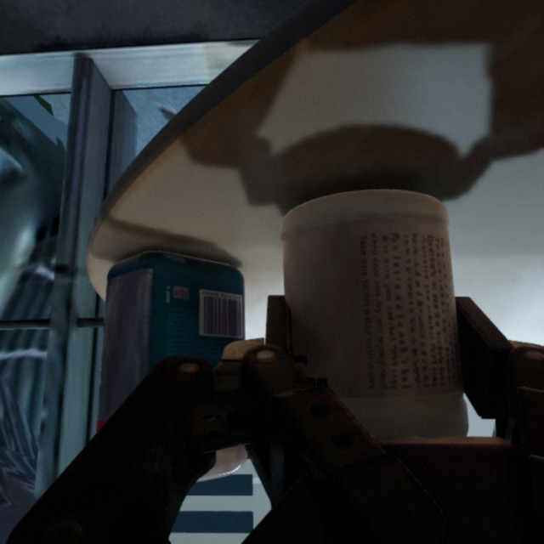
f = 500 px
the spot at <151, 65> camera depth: 1.728 m
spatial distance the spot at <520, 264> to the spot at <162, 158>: 0.203 m
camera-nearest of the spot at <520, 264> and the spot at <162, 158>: The spot at <162, 158>
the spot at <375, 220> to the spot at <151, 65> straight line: 1.792 m
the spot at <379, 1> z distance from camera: 0.080 m
